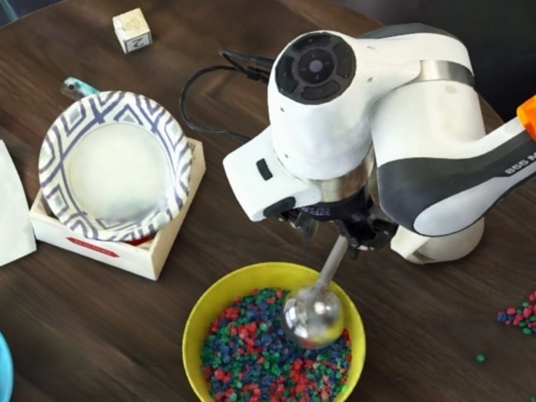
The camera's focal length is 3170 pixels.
The width of the patterned bowl at (131,168) is about 0.15 meters.
The distance from the camera to the silver ladle at (314,317) comes out to 3.04 meters.
